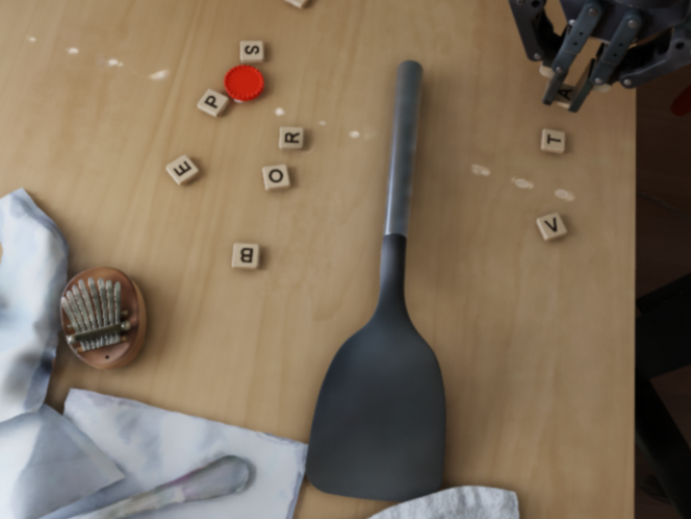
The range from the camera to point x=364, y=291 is 0.433 m.
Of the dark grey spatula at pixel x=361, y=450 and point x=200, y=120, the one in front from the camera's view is the dark grey spatula at pixel x=361, y=450.
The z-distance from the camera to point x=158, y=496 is 0.373 m.
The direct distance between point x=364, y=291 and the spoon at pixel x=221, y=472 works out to 0.159 m.
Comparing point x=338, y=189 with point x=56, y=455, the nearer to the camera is point x=56, y=455.
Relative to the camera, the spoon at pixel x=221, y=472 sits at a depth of 0.380 m.
